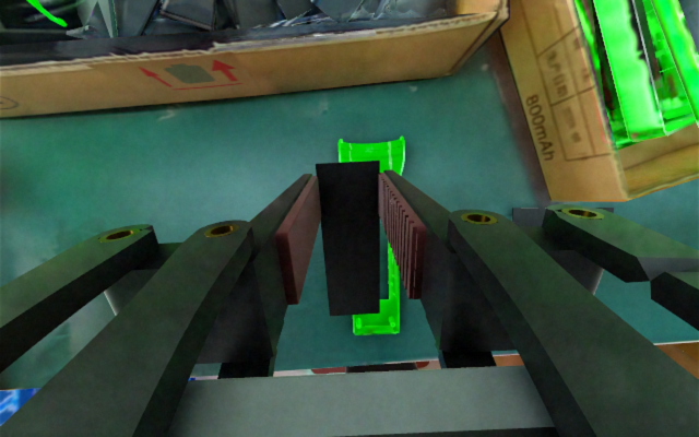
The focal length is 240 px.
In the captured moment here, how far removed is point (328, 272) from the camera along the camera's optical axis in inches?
5.50

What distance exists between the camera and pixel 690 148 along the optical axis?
0.197 metres

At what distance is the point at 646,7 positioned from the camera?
0.140 meters

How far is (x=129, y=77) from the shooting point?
16.3 centimetres

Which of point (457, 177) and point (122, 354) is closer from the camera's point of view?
point (122, 354)

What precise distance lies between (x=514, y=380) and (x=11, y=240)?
37.8 centimetres

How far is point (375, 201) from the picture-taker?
0.125 metres

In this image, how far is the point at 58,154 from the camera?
8.54 inches

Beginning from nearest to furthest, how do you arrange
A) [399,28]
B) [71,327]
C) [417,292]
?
[417,292]
[399,28]
[71,327]

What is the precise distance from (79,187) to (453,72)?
0.345 m

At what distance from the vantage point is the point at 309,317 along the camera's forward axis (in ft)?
0.760

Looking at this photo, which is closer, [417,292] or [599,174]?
[417,292]

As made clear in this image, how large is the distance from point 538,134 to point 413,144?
0.311 ft

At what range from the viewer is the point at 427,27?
146mm

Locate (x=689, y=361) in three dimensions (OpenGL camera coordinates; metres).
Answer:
(0.400, -0.168, -0.288)

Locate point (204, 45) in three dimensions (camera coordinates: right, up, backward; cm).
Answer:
(-8.2, 9.8, -13.9)

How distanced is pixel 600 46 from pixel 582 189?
0.090m
